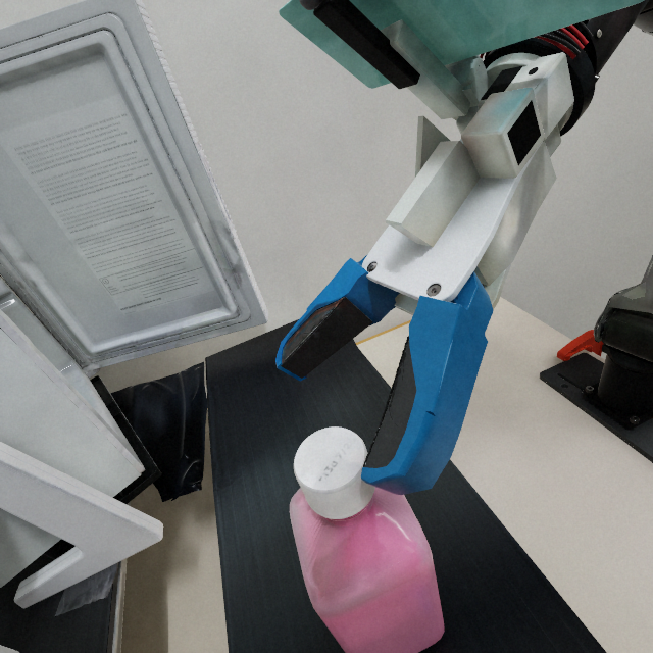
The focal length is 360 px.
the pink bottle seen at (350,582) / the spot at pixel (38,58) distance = 22.2 inches
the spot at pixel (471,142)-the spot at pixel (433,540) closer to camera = the spot at pixel (471,142)
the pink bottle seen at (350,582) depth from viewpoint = 7.3 inches
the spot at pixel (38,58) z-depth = 15.3 inches
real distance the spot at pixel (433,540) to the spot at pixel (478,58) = 13.9 inches
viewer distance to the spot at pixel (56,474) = 12.4 inches
